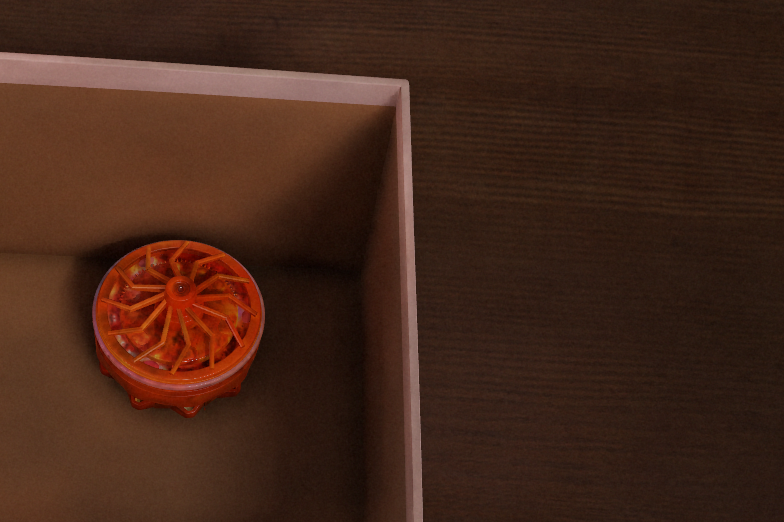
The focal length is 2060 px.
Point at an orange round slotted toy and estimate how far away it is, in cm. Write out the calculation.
Pixel: (188, 335)
Endpoints: (92, 312), (259, 341)
Size in the image = √((259 − 92)² + (341 − 312)²) = 169 px
Real size ≈ 5.1 cm
Depth = focal length × real size ÷ size in the image = 2060 × 5.1 ÷ 169 = 62.2 cm
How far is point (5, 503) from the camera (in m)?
0.606
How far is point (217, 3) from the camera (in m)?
0.723
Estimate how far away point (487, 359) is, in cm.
65.5
